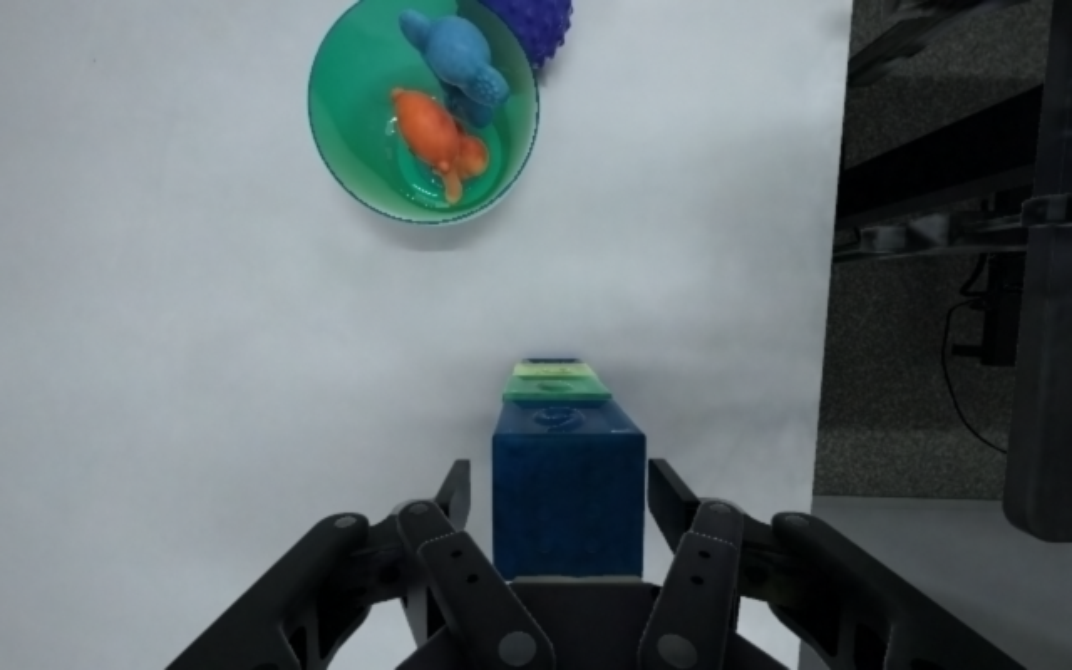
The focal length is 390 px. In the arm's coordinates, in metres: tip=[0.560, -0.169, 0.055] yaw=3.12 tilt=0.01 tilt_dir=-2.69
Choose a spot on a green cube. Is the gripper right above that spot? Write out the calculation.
Green cube: at (538, 387)
Going straight down, the gripper lands at: (554, 450)
Gap right in the image ≈ -0.008 m
Gap up in the image ≈ 0.027 m
Image right, in the arm's axes = (cos(yaw), sin(yaw)) = (cos(3.12), sin(3.12)) = (-1.000, 0.022)
Image up, in the arm's axes = (-sin(yaw), cos(yaw)) = (-0.022, -1.000)
Move = gap right × image right + gap up × image up = -0.008 × (-1.000, 0.022) + 0.027 × (-0.022, -1.000) = (0.007, -0.027) m
Target = tip + move = (0.560, -0.169) + (0.007, -0.027) = (0.567, -0.196) m
Length of the move = √(0.007² + (-0.027)²) = 0.028 m
Lined up (within 0.02 m)? 0.028 ≥ 0.02, so no
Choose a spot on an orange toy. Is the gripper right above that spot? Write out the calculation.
Orange toy: at (427, 133)
Going straight down, the gripper lands at: (554, 450)
Gap right in the image ≈ -0.080 m
Gap up in the image ≈ 0.185 m
Image right, in the arm's axes = (cos(yaw), sin(yaw)) = (cos(3.12), sin(3.12)) = (-1.000, 0.022)
Image up, in the arm's axes = (-sin(yaw), cos(yaw)) = (-0.022, -1.000)
Move = gap right × image right + gap up × image up = -0.080 × (-1.000, 0.022) + 0.185 × (-0.022, -1.000) = (0.076, -0.187) m
Target = tip + move = (0.560, -0.169) + (0.076, -0.187) = (0.636, -0.356) m
Length of the move = √(0.076² + (-0.187)²) = 0.202 m
Lined up (within 0.02 m)? 0.202 ≥ 0.02, so no
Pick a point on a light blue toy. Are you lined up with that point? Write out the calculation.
Light blue toy: at (459, 62)
Going straight down, the gripper lands at: (554, 450)
Gap right in the image ≈ -0.056 m
Gap up in the image ≈ 0.221 m
Image right, in the arm's axes = (cos(yaw), sin(yaw)) = (cos(3.12), sin(3.12)) = (-1.000, 0.022)
Image up, in the arm's axes = (-sin(yaw), cos(yaw)) = (-0.022, -1.000)
Move = gap right × image right + gap up × image up = -0.056 × (-1.000, 0.022) + 0.221 × (-0.022, -1.000) = (0.051, -0.222) m
Target = tip + move = (0.560, -0.169) + (0.051, -0.222) = (0.611, -0.391) m
Length of the move = √(0.051² + (-0.222)²) = 0.228 m
Lined up (within 0.02 m)? 0.228 ≥ 0.02, so no
